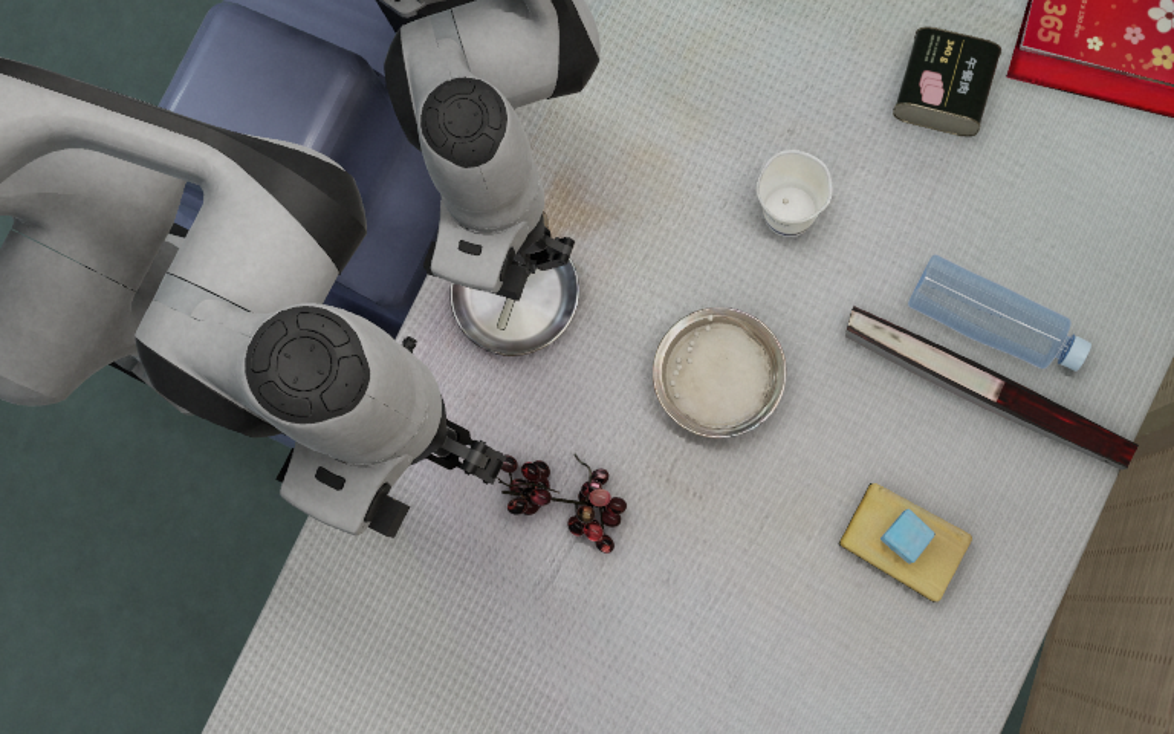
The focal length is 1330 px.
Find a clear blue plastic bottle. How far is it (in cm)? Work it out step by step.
Location: (939, 288)
Edge pixels: (919, 279), (1068, 351)
Span in pixels = √((1068 - 919)² + (351 - 279)²) = 165 px
Real span ≈ 16.1 cm
Depth = focal length · real span / span in pixels = 1330 · 16.1 / 165 = 129.8 cm
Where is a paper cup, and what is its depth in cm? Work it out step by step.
Location: (774, 184)
Edge pixels: (765, 222), (817, 158)
Span in pixels = √((817 - 765)² + (222 - 158)²) = 82 px
Real span ≈ 8.6 cm
Depth = focal length · real span / span in pixels = 1330 · 8.6 / 82 = 139.5 cm
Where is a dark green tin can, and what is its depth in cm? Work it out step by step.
Location: (948, 78)
Edge pixels: (933, 129), (960, 33)
Span in pixels = √((960 - 933)² + (129 - 33)²) = 100 px
Real span ≈ 10.0 cm
Depth = focal length · real span / span in pixels = 1330 · 10.0 / 100 = 133.0 cm
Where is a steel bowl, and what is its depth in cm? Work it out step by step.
Location: (661, 369)
Edge pixels: (653, 373), (787, 373)
Span in pixels = 787 - 653 = 134 px
Real span ≈ 13.5 cm
Depth = focal length · real span / span in pixels = 1330 · 13.5 / 134 = 134.0 cm
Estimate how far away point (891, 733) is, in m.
1.302
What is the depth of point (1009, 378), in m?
1.348
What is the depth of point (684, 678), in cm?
133.5
